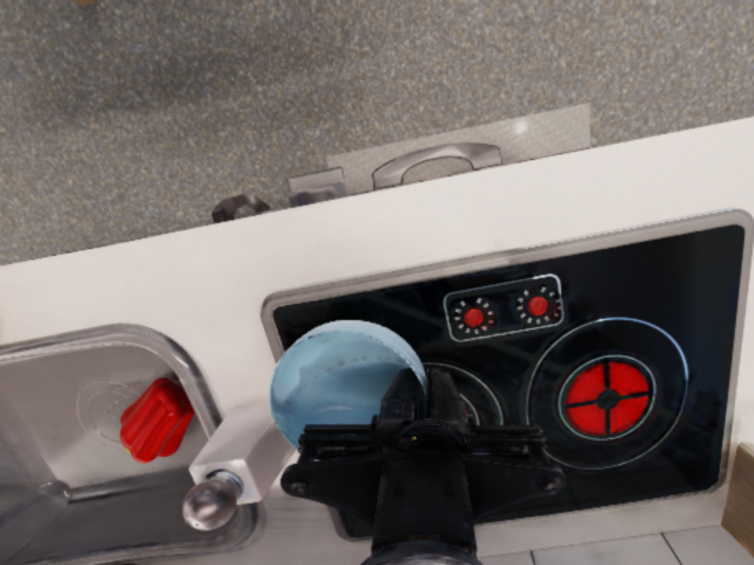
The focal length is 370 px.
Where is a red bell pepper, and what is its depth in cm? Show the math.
Location: (163, 427)
Edges: (137, 400), (180, 443)
Size in the image = √((180 - 137)² + (443 - 400)²) = 61 px
Actual size ≈ 4.9 cm
Depth = focal length × actual size / size in the image = 370 × 4.9 / 61 = 29.7 cm
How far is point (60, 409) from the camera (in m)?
0.333
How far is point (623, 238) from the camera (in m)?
0.216
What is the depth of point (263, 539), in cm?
30.2
